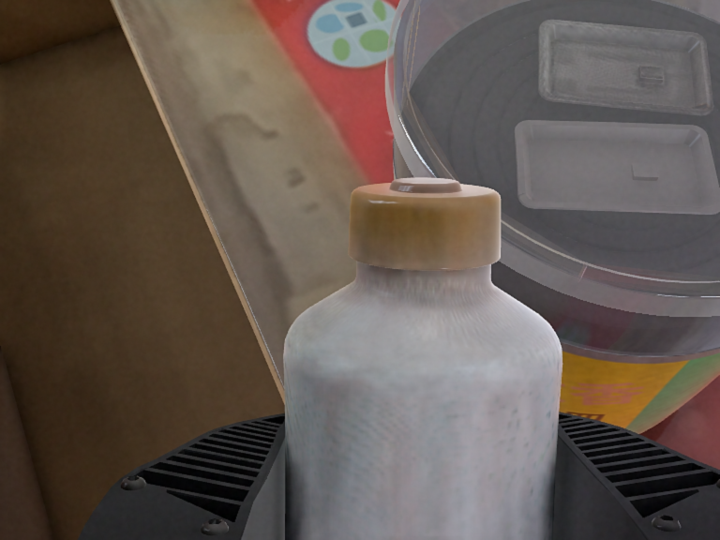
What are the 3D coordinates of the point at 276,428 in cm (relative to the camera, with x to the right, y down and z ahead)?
(-1.6, 3.1, 16.5)

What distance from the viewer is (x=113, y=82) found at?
0.591 m

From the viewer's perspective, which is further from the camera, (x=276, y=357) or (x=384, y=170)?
(x=384, y=170)

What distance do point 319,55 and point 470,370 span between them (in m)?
0.288

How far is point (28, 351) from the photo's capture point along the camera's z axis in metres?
0.494

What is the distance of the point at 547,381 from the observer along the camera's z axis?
5.58 inches

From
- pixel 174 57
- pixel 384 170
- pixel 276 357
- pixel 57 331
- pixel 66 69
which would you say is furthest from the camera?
pixel 66 69

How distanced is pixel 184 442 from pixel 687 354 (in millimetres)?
315

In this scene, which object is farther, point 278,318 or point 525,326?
point 278,318

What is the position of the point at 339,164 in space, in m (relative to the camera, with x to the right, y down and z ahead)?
(-0.009, -0.045, 0.366)

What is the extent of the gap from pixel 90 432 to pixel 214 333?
8.7 centimetres

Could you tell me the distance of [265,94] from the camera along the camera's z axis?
38.5 centimetres

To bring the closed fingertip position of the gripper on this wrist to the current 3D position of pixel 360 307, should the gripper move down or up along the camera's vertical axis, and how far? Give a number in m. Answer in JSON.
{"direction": "up", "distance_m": 0.035}

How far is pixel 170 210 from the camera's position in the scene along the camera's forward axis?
54.0 cm

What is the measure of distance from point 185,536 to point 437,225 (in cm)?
6.1

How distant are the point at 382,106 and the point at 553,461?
254 mm

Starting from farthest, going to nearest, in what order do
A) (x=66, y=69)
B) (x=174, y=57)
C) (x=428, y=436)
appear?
1. (x=66, y=69)
2. (x=174, y=57)
3. (x=428, y=436)

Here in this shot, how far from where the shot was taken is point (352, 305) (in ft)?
0.481

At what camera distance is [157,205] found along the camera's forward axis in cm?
54.1

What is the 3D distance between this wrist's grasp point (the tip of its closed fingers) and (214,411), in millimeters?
310

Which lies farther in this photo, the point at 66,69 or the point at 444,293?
the point at 66,69

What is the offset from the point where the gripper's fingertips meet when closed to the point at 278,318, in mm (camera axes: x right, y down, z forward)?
(-42, -23, 150)

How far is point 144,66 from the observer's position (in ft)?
1.292

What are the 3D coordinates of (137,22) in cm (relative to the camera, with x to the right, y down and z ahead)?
(-10.6, -11.8, 40.7)

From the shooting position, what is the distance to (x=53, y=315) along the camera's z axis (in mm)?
505

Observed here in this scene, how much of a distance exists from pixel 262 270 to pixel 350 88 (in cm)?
9.9

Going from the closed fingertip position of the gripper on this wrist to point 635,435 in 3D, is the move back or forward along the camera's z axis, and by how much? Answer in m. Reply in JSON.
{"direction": "back", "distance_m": 0.022}
